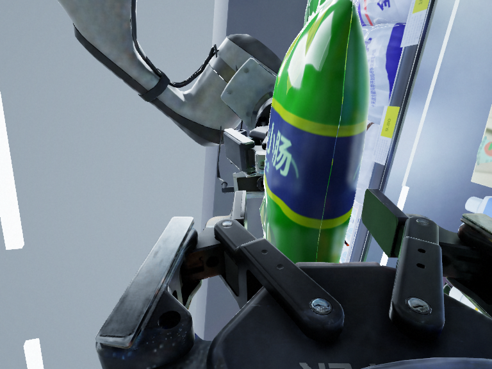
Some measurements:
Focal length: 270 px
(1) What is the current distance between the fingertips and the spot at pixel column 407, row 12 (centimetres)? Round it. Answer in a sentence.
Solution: From the fingertips, the distance to the spot at pixel column 407, row 12 comes to 44 cm.
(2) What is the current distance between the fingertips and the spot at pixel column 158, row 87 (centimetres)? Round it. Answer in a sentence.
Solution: From the fingertips, the distance to the spot at pixel column 158, row 87 comes to 29 cm.
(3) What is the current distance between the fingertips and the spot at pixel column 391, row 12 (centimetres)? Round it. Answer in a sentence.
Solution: From the fingertips, the distance to the spot at pixel column 391, row 12 comes to 45 cm.
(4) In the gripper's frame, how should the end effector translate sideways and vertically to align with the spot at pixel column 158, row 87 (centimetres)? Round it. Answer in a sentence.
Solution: The alignment correction needed for the spot at pixel column 158, row 87 in gripper coordinates is 16 cm to the left and 5 cm up.
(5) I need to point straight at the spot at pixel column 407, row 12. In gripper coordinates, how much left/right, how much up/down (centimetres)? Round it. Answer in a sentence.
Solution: The in-plane displacement from the gripper axis to the spot at pixel column 407, row 12 amounts to 21 cm to the right and 16 cm up.
